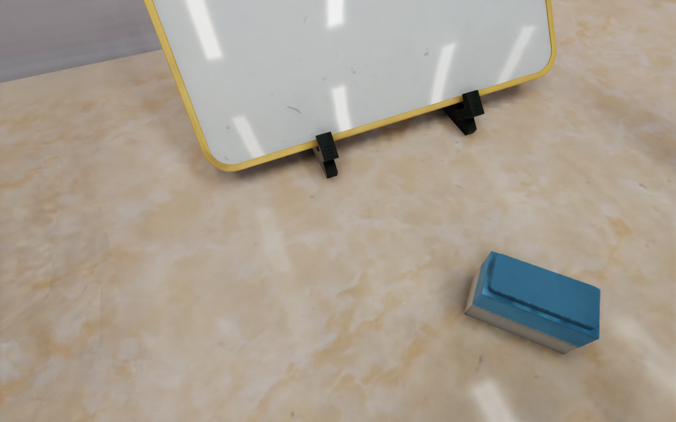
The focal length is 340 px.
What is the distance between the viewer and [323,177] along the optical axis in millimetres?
310

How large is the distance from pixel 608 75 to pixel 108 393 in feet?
1.822

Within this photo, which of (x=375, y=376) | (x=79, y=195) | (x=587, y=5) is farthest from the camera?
(x=587, y=5)

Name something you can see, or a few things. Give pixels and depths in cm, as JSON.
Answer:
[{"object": "black holder", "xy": [457, 113], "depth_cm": 33.6}]

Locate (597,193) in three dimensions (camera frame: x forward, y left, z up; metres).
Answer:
(0.291, -0.222, 0.015)

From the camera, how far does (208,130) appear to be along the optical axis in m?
0.274

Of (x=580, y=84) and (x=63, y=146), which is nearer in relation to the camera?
(x=63, y=146)

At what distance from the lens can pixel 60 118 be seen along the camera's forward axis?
370 mm

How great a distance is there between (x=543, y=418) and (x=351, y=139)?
26.1 cm

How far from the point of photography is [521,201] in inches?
11.35

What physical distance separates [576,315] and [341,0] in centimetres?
28.3

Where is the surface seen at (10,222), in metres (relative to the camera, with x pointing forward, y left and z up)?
(0.291, 0.281, -0.010)

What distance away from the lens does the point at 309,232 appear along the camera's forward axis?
27.6 centimetres

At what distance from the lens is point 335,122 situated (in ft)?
0.978

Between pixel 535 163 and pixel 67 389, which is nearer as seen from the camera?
pixel 67 389

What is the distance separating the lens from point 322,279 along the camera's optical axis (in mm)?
252

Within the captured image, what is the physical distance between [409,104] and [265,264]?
192mm

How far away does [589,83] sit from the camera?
379 millimetres
